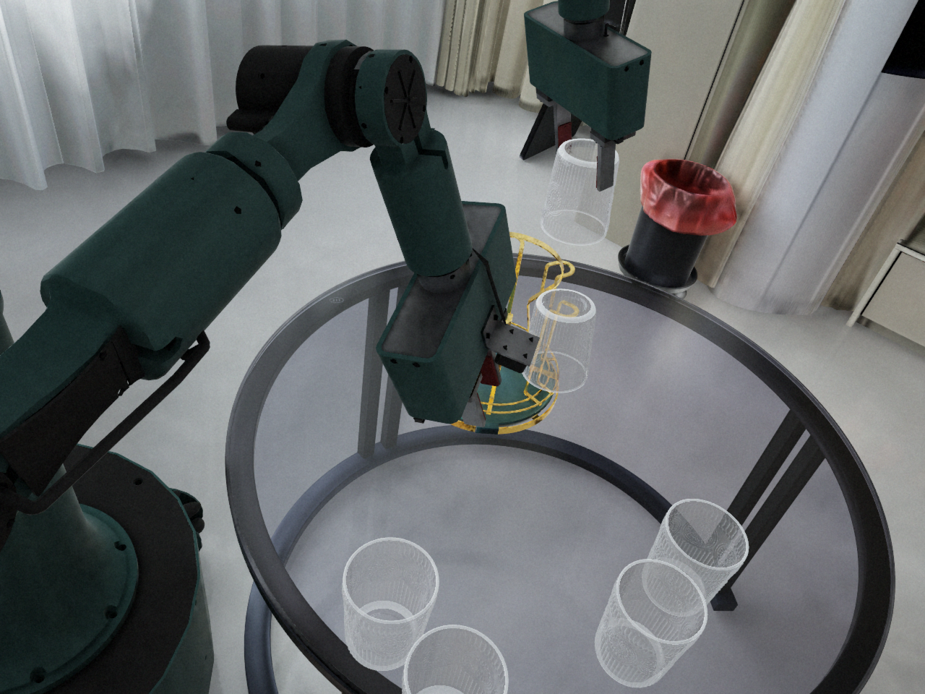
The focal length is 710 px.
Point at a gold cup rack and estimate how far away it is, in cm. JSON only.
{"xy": [540, 243], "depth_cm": 77.8}
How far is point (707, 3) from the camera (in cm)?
167.9
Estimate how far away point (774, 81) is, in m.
1.663
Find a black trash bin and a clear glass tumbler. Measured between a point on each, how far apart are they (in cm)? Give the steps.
Black trash bin: at (697, 199), depth ≈ 168.7 cm
Clear glass tumbler: at (400, 593), depth ≈ 64.7 cm
Difference across the image ≈ 84.7 cm
Depth difference = 168.7 - 64.7 = 104.0 cm
Straight-line distance = sqrt(difference across the image^2 + depth difference^2) = sqrt(84.7^2 + 104.0^2) = 134.1 cm
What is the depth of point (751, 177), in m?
1.772
